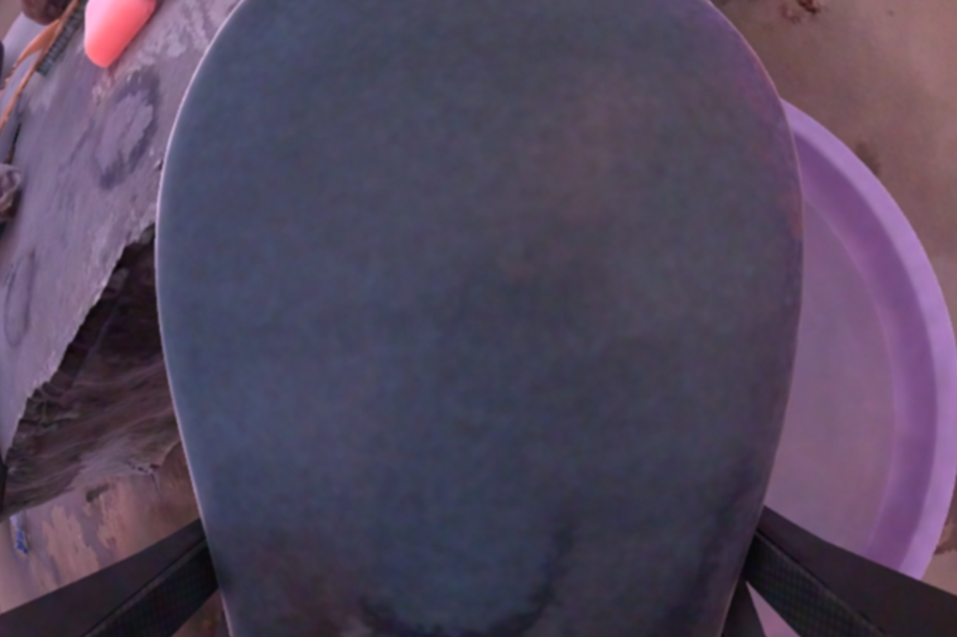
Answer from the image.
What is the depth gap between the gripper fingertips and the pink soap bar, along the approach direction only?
218 millimeters along the approach axis.
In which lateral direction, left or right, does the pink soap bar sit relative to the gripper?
Left for the pink soap bar.
